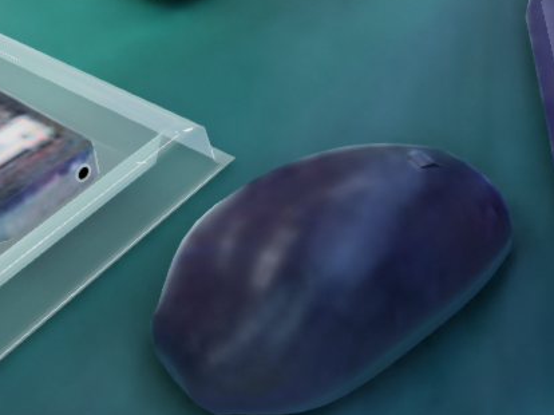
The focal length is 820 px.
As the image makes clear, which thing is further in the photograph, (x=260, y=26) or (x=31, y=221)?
(x=260, y=26)

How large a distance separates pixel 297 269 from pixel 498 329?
2.67 inches

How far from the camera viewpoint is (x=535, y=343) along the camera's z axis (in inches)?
9.02

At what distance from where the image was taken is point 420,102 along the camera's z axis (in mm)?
311

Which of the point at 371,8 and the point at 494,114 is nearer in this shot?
the point at 494,114

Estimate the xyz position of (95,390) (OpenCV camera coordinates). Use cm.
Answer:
(-4.8, 4.8, 21.9)

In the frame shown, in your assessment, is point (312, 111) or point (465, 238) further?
point (312, 111)

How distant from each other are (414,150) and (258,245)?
68 mm

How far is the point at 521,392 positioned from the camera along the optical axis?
0.218m

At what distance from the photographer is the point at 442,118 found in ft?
0.996

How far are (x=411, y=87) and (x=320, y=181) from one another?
11.5 cm

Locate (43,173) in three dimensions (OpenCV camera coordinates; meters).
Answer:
(-0.073, -0.011, 0.255)

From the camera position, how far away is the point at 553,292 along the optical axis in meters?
0.243

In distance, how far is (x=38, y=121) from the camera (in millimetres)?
274

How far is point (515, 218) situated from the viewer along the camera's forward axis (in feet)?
0.869

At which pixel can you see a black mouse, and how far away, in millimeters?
(281, 287), 201 millimeters

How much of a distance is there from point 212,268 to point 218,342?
0.019 meters

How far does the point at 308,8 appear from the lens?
36.2cm
